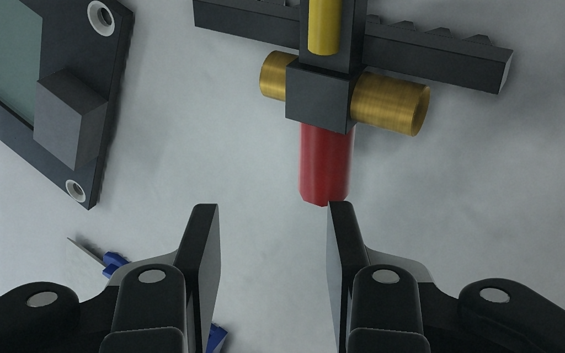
Operator: Which gripper-frame move puts the fingers right at the black bar at x=324, y=80 in millimetres?
Robot: right: 14 mm; up: 38 mm; forward: 17 mm
Operator: How far from the tips of my gripper is point x=364, y=11 in millimetres?
Robot: about 64 mm
Operator: In gripper-forward terms, how far away is point x=472, y=106 from the tips in millimetres?
Robot: about 28 mm
Operator: Give the along-axis distance from the fingertip plane to point x=284, y=237. I need it in millimetres.
Robot: about 79 mm
